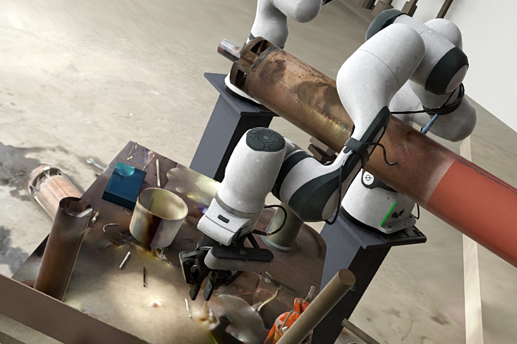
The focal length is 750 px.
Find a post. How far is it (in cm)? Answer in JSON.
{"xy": [339, 287], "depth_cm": 95.7}
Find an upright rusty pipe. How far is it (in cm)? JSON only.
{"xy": [54, 257], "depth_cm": 122.9}
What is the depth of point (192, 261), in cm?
135.8
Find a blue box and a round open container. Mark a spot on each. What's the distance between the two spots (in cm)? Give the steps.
Blue box: pixel (118, 191), depth ≈ 164.9 cm
Round open container: pixel (159, 204), depth ≈ 162.8 cm
Difference across the image ≈ 9.6 cm
Depth difference = 164.9 − 162.8 = 2.1 cm
Total distance = √(difference across the image² + depth difference²) = √(9.6² + 2.1²) = 9.8 cm
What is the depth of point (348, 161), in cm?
131.2
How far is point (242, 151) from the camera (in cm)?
126.1
